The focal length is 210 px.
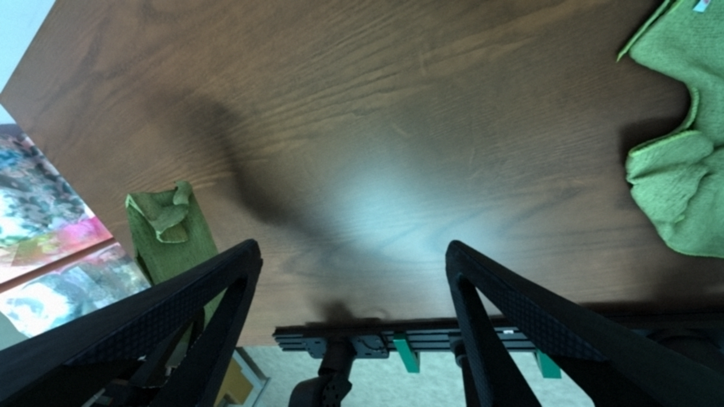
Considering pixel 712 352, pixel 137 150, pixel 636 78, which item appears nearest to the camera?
pixel 636 78

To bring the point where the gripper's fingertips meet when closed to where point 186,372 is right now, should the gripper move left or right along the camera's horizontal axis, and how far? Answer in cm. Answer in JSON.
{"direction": "left", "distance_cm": 5.2}

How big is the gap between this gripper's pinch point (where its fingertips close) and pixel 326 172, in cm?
25.6

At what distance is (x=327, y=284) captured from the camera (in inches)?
17.29

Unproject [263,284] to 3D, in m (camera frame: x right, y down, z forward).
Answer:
(-0.228, 0.187, 0.491)

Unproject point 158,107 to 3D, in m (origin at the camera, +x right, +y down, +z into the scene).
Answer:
(-0.355, -0.168, 0.369)

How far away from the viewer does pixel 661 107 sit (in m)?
0.215

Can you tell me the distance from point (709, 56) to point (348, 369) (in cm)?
61.0

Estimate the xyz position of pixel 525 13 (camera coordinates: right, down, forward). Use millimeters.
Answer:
(164, -191, 213)

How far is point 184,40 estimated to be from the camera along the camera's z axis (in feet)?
1.018

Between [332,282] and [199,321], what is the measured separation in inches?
8.66

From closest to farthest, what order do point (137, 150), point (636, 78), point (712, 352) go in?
1. point (636, 78)
2. point (712, 352)
3. point (137, 150)

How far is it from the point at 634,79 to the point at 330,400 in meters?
0.569

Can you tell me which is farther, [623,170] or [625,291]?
[625,291]

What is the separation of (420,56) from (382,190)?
17.5 cm

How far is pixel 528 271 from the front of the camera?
1.048ft

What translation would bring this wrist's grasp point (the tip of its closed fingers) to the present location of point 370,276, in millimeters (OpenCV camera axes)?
(21, 117, 304)

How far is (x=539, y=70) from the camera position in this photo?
0.227 m

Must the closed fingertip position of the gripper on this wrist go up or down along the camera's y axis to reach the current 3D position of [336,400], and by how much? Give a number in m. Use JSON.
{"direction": "down", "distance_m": 0.307}

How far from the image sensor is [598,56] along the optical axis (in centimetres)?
21.2

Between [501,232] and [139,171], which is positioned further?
[139,171]

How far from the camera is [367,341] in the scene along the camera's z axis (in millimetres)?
433

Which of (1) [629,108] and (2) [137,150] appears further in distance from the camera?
(2) [137,150]

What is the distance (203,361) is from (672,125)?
42.3 centimetres

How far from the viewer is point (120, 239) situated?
1.872 feet

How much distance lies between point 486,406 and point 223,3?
0.450 m

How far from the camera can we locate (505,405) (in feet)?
0.218
